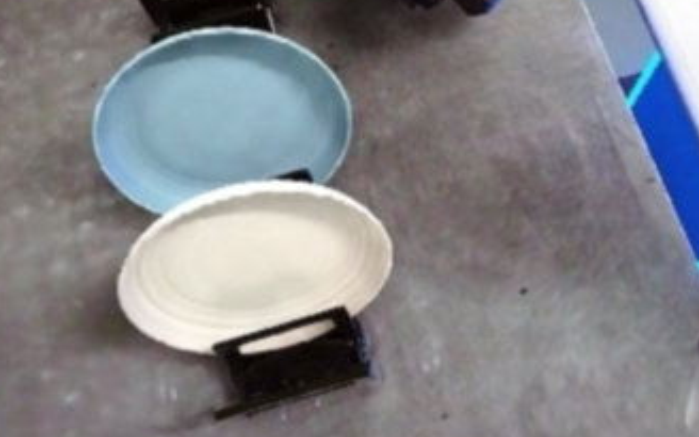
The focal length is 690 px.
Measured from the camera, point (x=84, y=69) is 27.2 in away.
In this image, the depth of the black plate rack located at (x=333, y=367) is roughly 23.0 in.
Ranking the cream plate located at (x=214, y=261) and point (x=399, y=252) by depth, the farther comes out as point (x=399, y=252).
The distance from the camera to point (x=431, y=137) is 25.1 in.
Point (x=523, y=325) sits 23.1 in from the camera.
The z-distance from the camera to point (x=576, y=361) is 22.6 in.
